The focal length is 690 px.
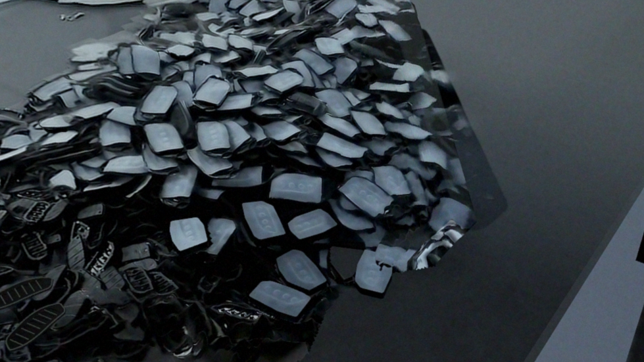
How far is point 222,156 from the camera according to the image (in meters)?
0.692

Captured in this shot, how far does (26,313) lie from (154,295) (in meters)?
0.111

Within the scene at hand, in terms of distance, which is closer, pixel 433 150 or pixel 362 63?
pixel 433 150

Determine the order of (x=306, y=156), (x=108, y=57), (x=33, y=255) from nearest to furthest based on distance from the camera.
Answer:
(x=33, y=255) → (x=306, y=156) → (x=108, y=57)

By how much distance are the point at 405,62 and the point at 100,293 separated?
50.3 centimetres

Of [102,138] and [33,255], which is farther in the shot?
[102,138]

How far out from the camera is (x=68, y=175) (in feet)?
2.347

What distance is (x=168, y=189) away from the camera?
667 millimetres

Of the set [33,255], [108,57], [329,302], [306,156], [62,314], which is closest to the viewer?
[62,314]

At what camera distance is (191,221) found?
2.107 ft

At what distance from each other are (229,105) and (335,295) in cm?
25.5

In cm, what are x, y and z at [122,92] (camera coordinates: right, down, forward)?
(-22.7, -10.0, 78.1)

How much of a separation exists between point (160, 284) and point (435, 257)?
0.247m

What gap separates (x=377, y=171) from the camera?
2.296ft

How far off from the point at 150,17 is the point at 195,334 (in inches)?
29.15

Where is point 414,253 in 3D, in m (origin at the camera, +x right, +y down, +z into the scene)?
(0.084, 0.066, 0.622)

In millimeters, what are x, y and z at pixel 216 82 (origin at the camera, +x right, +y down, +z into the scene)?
(-119, -111, 772)

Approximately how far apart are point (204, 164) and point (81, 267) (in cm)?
15.0

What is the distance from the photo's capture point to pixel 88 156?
726 mm

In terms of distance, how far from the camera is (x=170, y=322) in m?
0.556

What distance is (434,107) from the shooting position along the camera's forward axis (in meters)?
0.865

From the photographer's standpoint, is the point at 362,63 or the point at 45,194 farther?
the point at 362,63

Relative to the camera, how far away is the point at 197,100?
0.754 m
